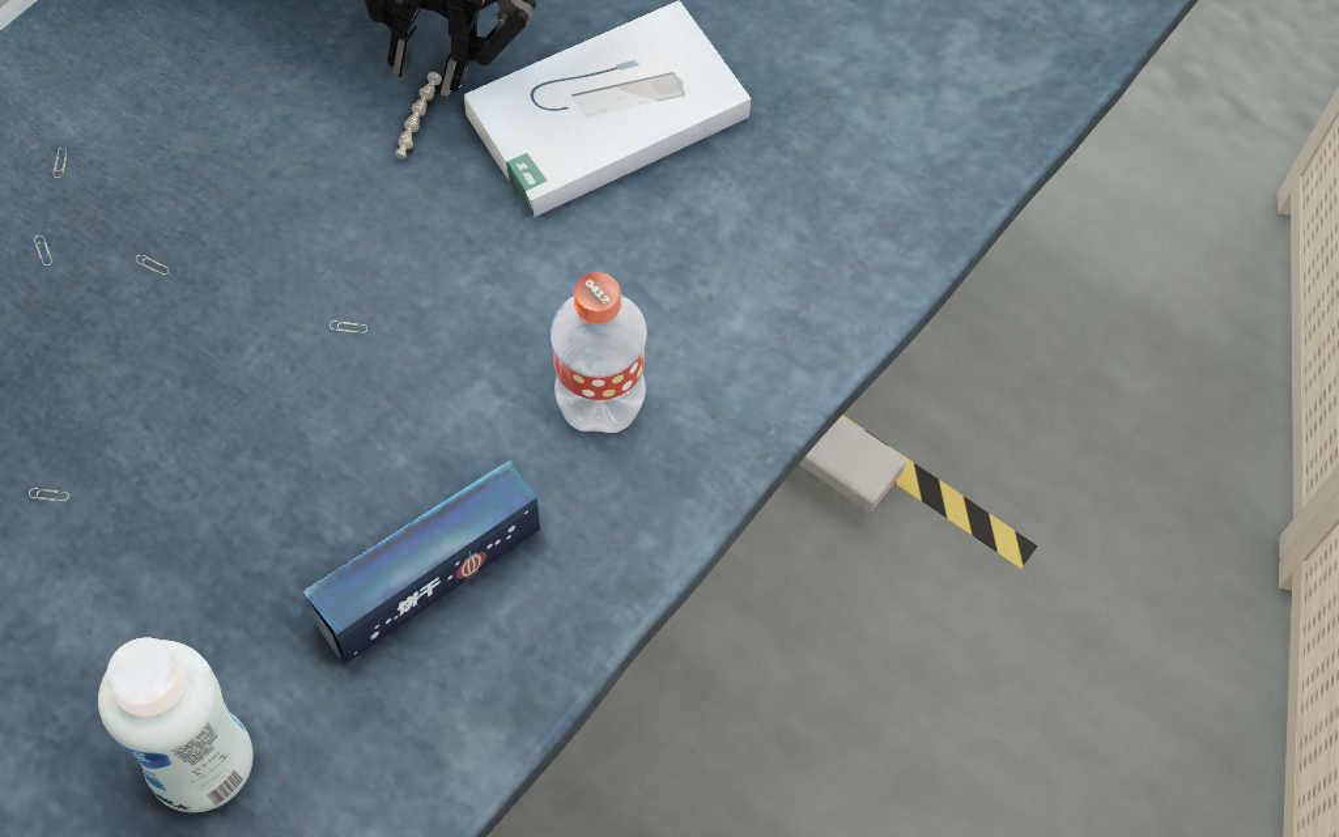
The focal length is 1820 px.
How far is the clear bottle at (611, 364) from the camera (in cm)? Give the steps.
Actual size ≈ 6.0 cm
Edges: (554, 364), (644, 364)
Apparent size = 644 − 554 = 90 px
Depth = focal length × actual size ÷ apparent size = 1820 × 6.0 ÷ 90 = 121.3 cm
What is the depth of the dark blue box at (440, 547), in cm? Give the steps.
Actual size ≈ 16.8 cm
Edges: (320, 630), (528, 487)
Apparent size = √((528 − 320)² + (630 − 487)²) = 252 px
Depth = focal length × actual size ÷ apparent size = 1820 × 16.8 ÷ 252 = 121.3 cm
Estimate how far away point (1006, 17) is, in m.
1.456
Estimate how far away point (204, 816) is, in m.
1.150
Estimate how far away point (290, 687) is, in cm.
118.9
